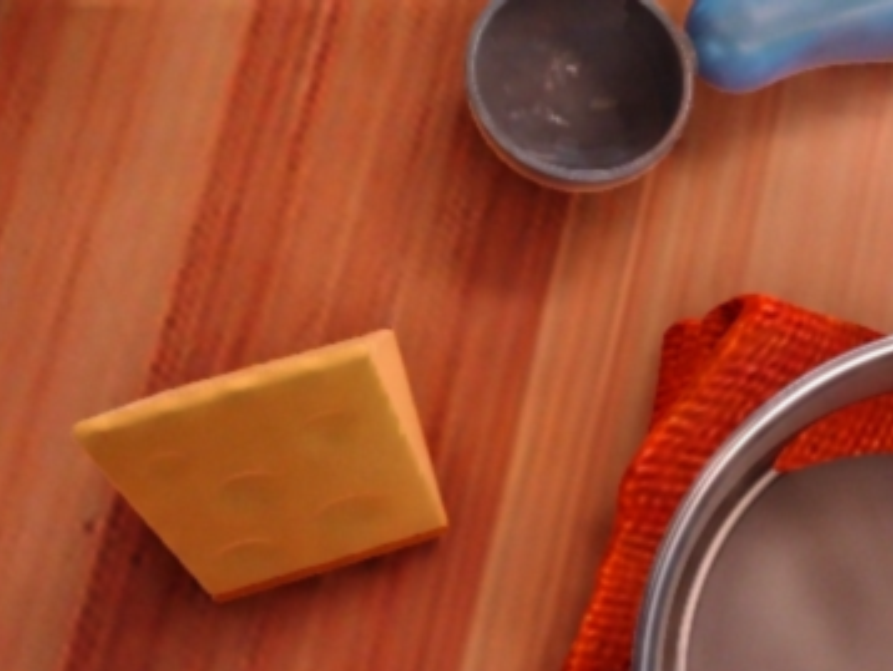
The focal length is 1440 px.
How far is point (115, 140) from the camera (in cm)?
24.3
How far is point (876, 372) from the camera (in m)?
0.20
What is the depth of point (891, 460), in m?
0.22
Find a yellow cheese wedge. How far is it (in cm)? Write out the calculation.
Location: (283, 475)
Opposite edges: (137, 512), (421, 431)
Size in pixels = √((421 − 137)² + (512 − 431)²) = 295 px
Real size ≈ 4.1 cm
Distance = focal length × real size / size in pixels = 1440 × 4.1 / 295 = 20.0 cm
